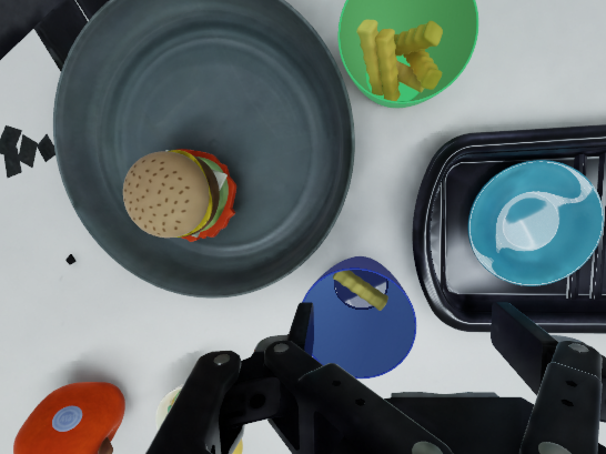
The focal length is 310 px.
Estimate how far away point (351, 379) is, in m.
0.084
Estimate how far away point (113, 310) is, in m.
0.322
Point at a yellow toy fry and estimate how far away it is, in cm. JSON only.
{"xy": [390, 74], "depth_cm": 22.5}
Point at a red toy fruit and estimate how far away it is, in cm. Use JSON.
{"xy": [87, 414], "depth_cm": 28.6}
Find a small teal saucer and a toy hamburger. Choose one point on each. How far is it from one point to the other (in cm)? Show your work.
Small teal saucer: at (528, 224), depth ≈ 25.2 cm
Toy hamburger: at (164, 184), depth ≈ 22.1 cm
Difference in the image plane ≈ 27.8 cm
Depth difference = 25.2 - 22.1 = 3.1 cm
Distance = √(difference in the image plane² + depth difference²) = √(27.8² + 3.1²) = 28.0 cm
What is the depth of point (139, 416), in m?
0.338
